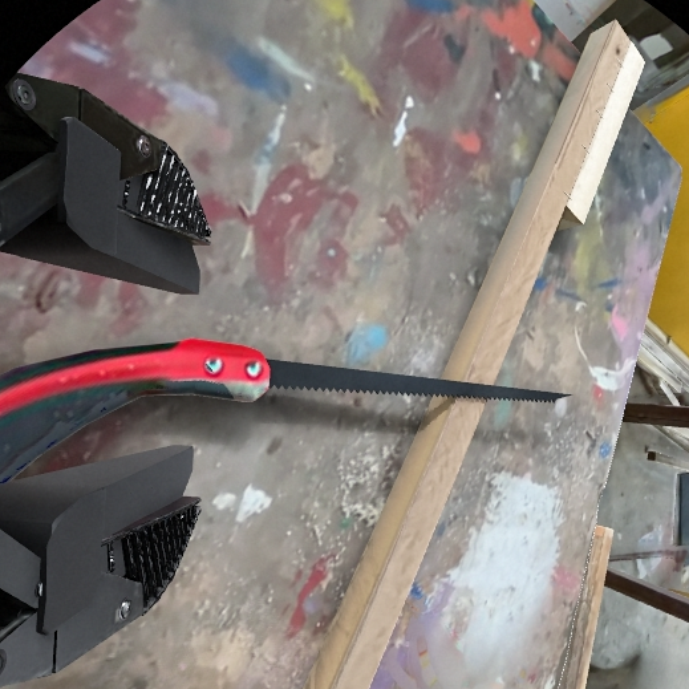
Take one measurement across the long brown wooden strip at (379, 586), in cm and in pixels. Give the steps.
Actual span ≈ 3.5 cm
Endpoints: (353, 574), (405, 598)
Span in the image = √((405 − 353)² + (598 − 574)²) = 57 px
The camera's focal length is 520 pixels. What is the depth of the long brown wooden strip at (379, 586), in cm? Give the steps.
Depth = focal length × actual span / span in the image = 520 × 3.5 / 57 = 31.9 cm
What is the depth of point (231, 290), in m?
0.282
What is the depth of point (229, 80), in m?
0.282
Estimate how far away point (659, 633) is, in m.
1.493
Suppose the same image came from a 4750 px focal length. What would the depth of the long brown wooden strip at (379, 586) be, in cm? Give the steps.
Depth = focal length × actual span / span in the image = 4750 × 3.5 / 57 = 291.7 cm
